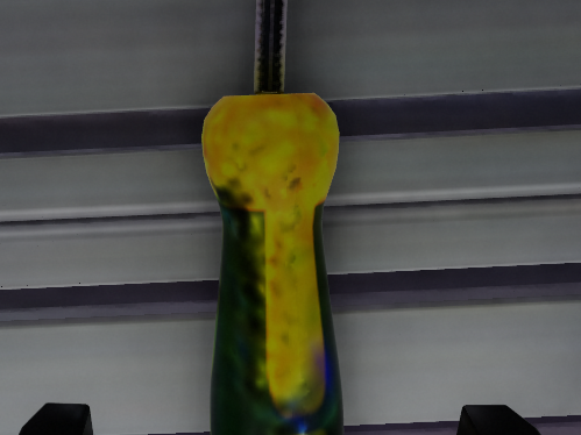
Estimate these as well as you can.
Query: Work out how far the point at (304, 42) is from the camera's viewpoint. Give it in centimeters.
Result: ~10.7 centimeters
Query: checking depth order, the point at (321, 154) or the point at (439, 29) nearer the camera?
Result: The point at (321, 154)
Query: between the point at (370, 222) and the point at (305, 430) which is further from camera
Result: The point at (370, 222)
Query: For this image, determine the depth of the point at (36, 292). Give it in centimeters.
Result: ~12.3 centimeters
Query: I'd like the distance from the camera to the point at (200, 262). Give it in centimeters.
Result: ~11.6 centimeters
